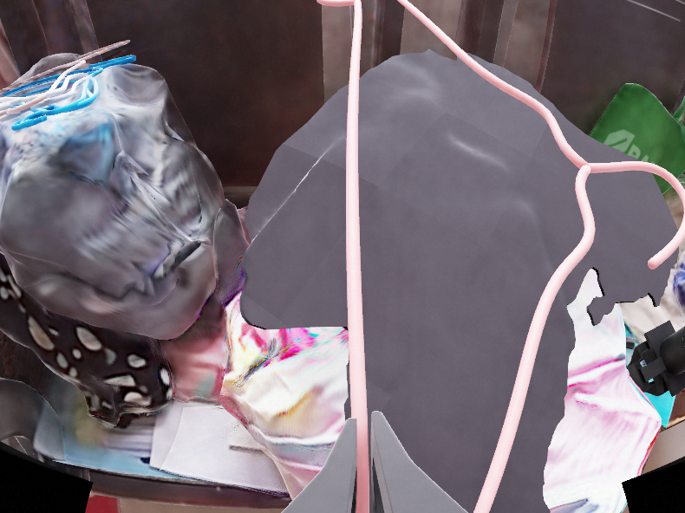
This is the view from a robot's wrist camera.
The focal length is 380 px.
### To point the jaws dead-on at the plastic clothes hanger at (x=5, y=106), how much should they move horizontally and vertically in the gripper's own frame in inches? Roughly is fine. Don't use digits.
Left nine inches; up five inches.

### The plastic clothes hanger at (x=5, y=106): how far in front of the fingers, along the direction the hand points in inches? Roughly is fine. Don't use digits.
Four inches.

